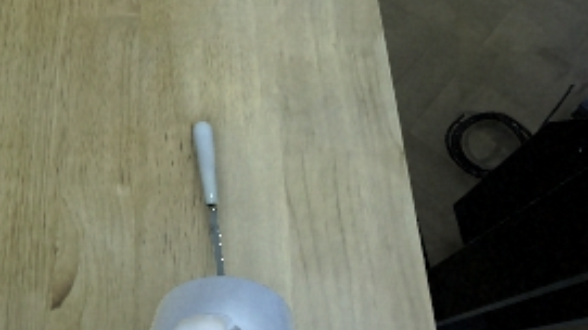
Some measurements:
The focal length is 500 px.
> The spoon at 200,137 is how far from the camera? A rough figure will do.
34 cm
> closest to cam between the spot at 406,250 and the spot at 508,55?
the spot at 406,250
> More than 200 cm between the camera and the spot at 521,137?
nope
